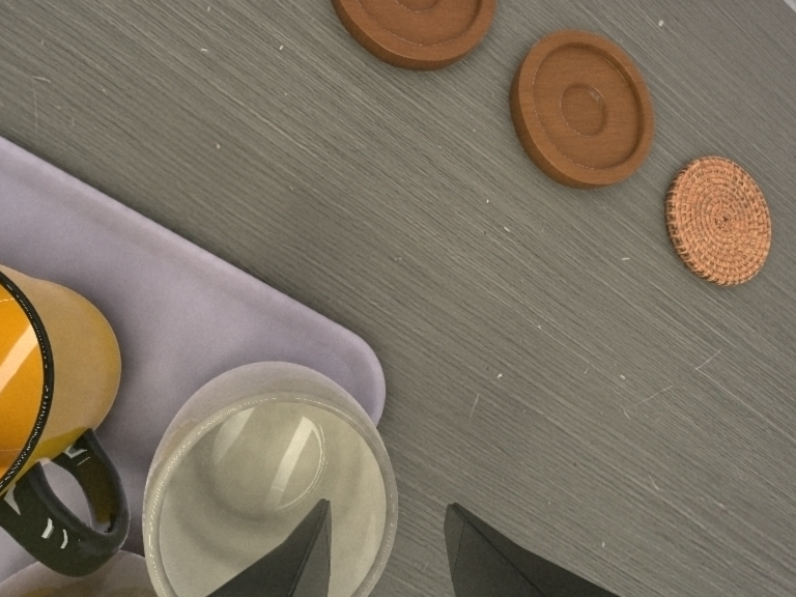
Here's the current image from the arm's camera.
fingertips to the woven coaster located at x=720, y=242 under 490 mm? yes
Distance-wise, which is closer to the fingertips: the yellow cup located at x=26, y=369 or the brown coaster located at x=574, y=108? the yellow cup
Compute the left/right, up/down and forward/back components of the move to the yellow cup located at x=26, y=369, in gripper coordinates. 155 mm to the left; 14 mm down; 72 mm forward
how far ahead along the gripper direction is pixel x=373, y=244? 154 mm
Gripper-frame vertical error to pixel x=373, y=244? 12 mm up
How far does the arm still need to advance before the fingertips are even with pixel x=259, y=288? 113 mm
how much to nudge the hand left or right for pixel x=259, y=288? 57 mm to the left
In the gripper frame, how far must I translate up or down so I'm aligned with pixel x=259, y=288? 4 mm up
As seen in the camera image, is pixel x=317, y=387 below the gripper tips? no
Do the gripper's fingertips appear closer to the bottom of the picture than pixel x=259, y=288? yes
